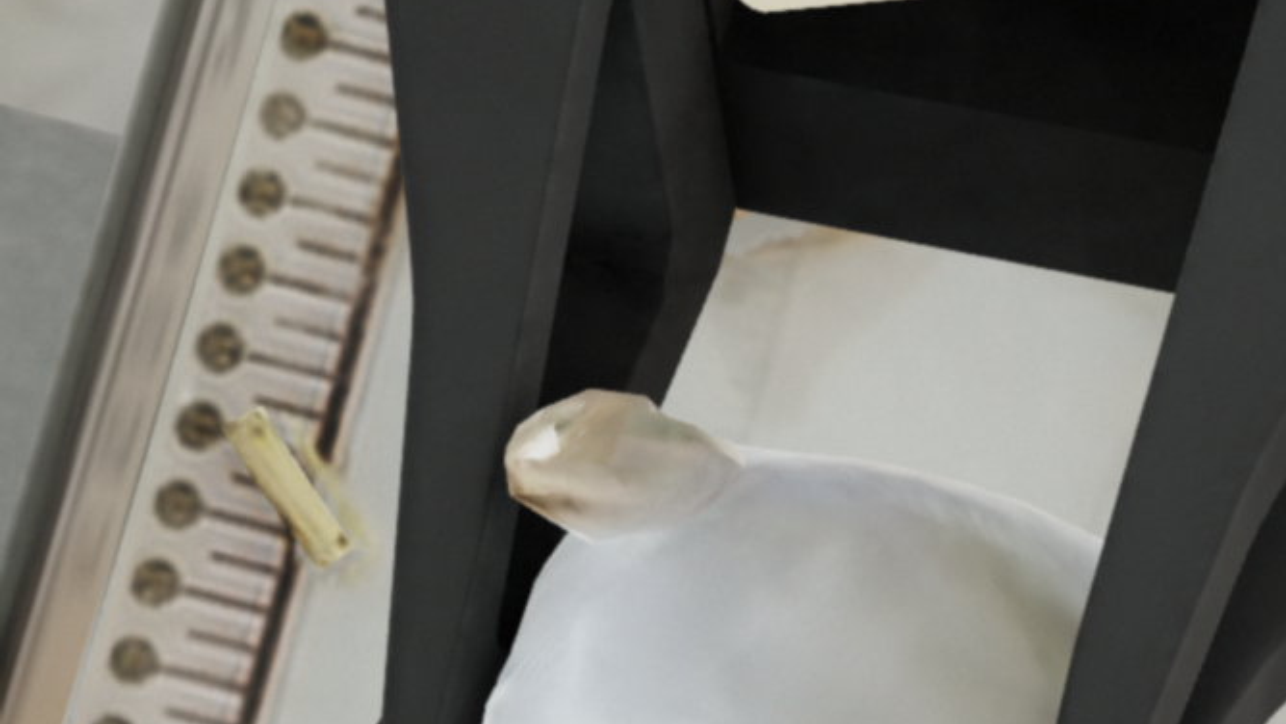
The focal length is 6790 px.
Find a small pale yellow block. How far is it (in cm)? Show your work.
Pixel: (283, 482)
Opposite edges: (240, 416), (334, 560)
Span in the image = √((334 − 240)² + (560 − 416)²) = 172 px
Actual span ≈ 2.1 cm
Distance from the camera = focal length × actual span / span in the image = 6790 × 2.1 / 172 = 82.9 cm
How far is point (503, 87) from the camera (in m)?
0.460
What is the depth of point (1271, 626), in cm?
47.4
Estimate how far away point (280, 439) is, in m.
0.817
